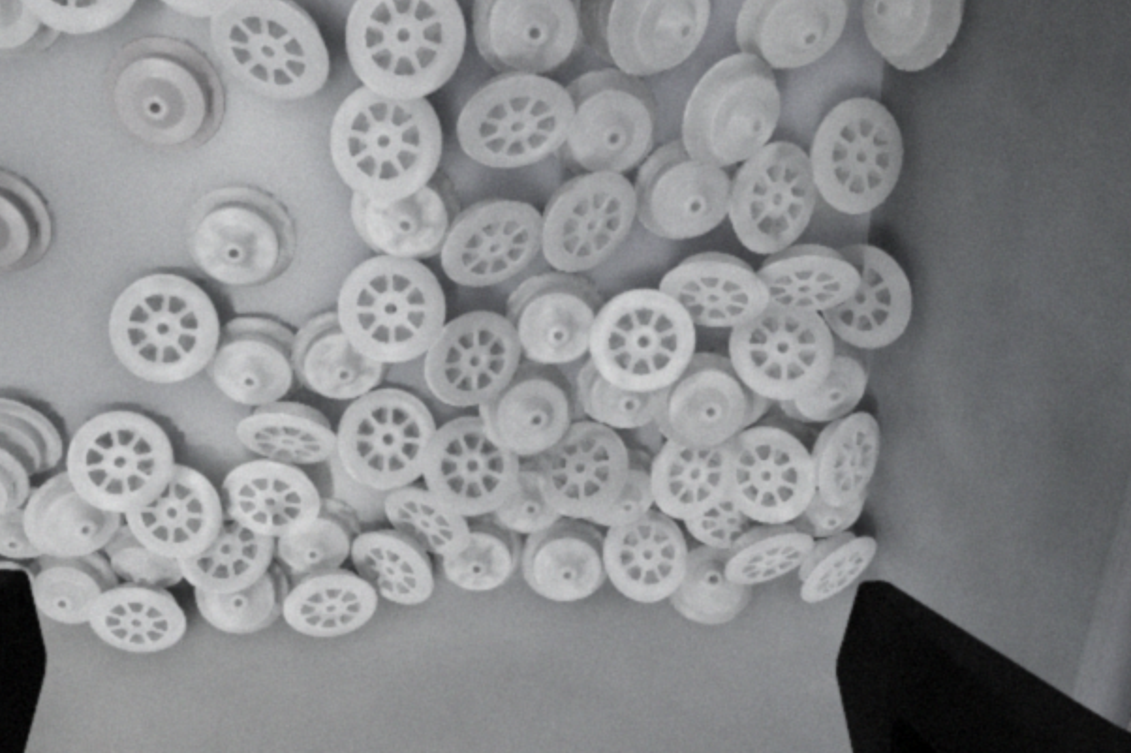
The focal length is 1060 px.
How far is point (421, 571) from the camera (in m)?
0.315
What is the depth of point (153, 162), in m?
0.263
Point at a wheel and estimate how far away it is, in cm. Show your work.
Position in the image: (863, 158)
Edges: (856, 97), (856, 213)
Span in the image = 213 - 97 = 116 px
Actual span: about 2.8 cm
Distance = focal length * actual span / span in the image = 1060 * 2.8 / 116 = 25.6 cm
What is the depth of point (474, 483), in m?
0.304
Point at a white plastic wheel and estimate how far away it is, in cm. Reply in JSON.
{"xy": [2, 205], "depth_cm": 25.9}
